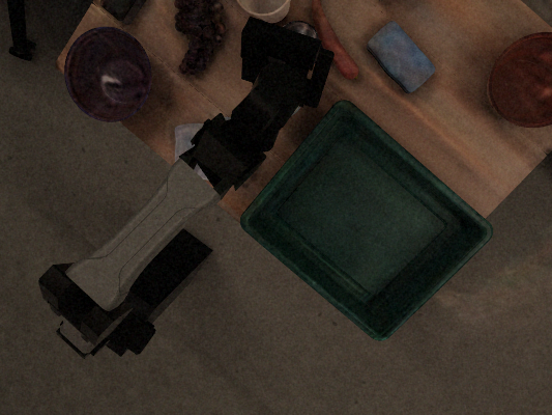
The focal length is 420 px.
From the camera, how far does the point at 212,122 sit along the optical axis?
1.661 ft

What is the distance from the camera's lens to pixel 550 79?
679mm

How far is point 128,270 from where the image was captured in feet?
1.51

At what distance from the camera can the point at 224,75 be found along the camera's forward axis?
751 mm

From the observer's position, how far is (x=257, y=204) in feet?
2.33

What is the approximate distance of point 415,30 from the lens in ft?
2.29

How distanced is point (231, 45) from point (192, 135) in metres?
0.18

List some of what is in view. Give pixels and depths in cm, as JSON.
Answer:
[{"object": "sponge", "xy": [405, 52], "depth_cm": 68.1}, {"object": "purple bowl", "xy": [96, 64], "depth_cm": 76.6}, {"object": "green tray", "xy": [370, 185], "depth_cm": 74.8}, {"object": "red bowl", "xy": [515, 88], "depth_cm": 69.0}, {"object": "dark purple grapes", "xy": [193, 28], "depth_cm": 71.5}]

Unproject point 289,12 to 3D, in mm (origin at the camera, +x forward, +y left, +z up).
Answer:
(719, -23, 336)

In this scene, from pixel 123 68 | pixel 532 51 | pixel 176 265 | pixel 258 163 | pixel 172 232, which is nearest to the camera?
pixel 172 232

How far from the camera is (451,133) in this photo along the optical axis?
0.72m

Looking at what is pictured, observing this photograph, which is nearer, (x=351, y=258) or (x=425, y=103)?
(x=425, y=103)

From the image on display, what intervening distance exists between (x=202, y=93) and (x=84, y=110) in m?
0.21

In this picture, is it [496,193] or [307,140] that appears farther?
[496,193]

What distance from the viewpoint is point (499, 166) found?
0.72m

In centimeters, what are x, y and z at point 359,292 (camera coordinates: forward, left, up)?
(78.5, -15.8, -15.9)

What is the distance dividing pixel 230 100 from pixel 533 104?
516 millimetres

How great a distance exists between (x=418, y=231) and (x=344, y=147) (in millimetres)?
203
